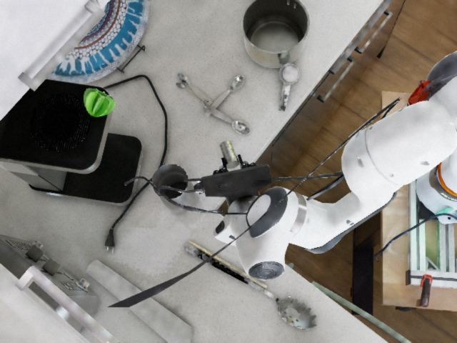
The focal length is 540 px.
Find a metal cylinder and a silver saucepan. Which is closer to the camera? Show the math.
Metal cylinder: at (230, 161), depth ≈ 127.5 cm
Silver saucepan: at (273, 30), depth ≈ 145.8 cm
Comparison: 127.5 < 145.8
Answer: metal cylinder
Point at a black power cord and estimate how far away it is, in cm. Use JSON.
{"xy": [161, 164], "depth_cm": 136.3}
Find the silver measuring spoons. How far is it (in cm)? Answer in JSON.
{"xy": [238, 126], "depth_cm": 139.2}
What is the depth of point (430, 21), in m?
2.447
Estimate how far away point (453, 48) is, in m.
2.405
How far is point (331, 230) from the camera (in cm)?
103.7
